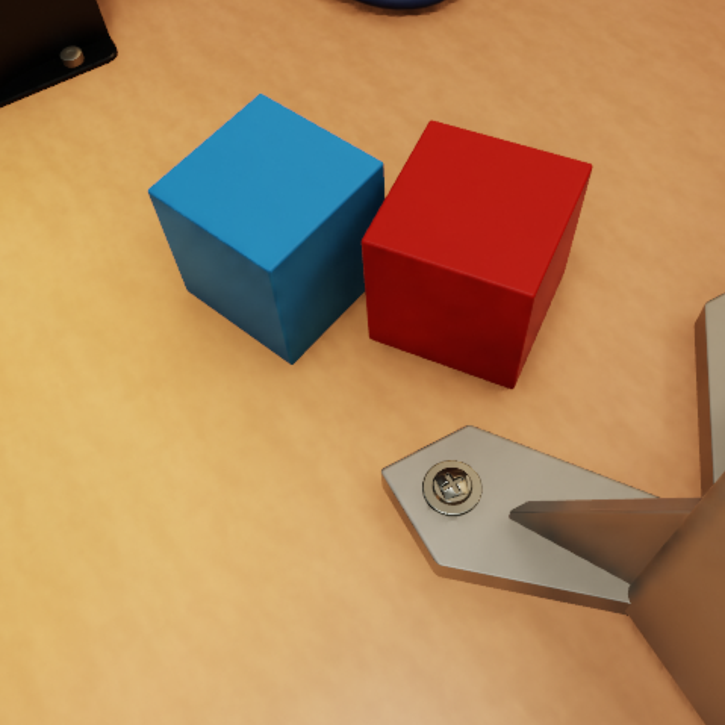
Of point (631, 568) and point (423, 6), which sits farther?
point (423, 6)

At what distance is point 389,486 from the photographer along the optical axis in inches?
7.42

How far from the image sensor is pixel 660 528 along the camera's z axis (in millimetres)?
148

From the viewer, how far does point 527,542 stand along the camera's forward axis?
180mm

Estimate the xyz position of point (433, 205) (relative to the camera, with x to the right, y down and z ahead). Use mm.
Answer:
(16, -35, 189)

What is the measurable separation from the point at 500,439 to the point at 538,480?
13mm

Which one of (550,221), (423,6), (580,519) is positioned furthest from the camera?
(423,6)

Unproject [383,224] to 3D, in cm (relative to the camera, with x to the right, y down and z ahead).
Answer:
(0.5, -3.0, 18.7)

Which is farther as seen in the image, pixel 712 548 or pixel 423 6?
pixel 423 6

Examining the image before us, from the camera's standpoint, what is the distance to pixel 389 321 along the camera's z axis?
0.21 m

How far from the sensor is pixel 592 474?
7.38 inches

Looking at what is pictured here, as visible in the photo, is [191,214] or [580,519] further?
[191,214]

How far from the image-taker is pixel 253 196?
0.635 feet

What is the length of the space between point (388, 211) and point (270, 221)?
0.03m

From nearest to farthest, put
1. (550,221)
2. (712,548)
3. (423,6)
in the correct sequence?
(712,548) < (550,221) < (423,6)

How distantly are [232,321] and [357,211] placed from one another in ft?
0.16

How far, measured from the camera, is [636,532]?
15.4cm

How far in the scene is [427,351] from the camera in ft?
0.69

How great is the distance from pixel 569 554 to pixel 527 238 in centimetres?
6.9

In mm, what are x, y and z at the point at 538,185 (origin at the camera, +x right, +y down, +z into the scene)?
(39, -39, 190)

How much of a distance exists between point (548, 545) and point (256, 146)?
11.5 centimetres

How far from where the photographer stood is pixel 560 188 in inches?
7.47

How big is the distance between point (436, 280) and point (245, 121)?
0.06 m
